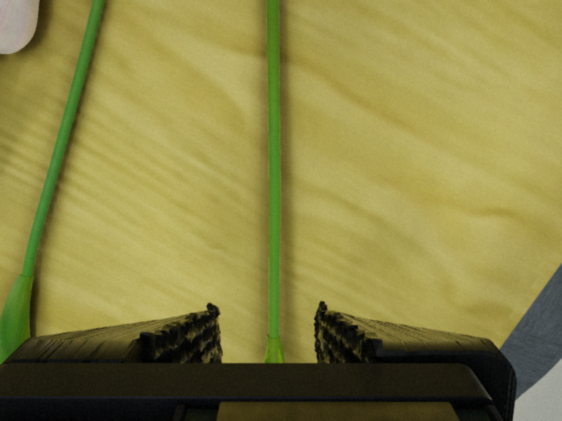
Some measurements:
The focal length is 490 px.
From the camera's viewpoint, is the point at (191, 314) closer in than the point at (83, 307)? Yes.
Estimate how far from the lens the tulip @ (274, 126) is. Tell me briefly. About 21.6 cm.
Estimate the camera's range to the point at (256, 38). Tell me briefly. Close to 21.8 cm.
Judge whether the point at (46, 7) lies more than 50 cm away from the camera. No.
From where this photo was taken, how far away is the point at (160, 82)? Tell me briefly. 22.3 cm.
How far into the scene is the point at (351, 147), counting from the camera? Answer in a sentence. The depth is 22.9 cm.
Please estimate how far the tulip @ (274, 126) lies from the point at (256, 38). Tell me briefly. Estimated: 4.1 cm.
what depth is the point at (112, 85) at
Answer in a sentence. The depth is 22.4 cm.
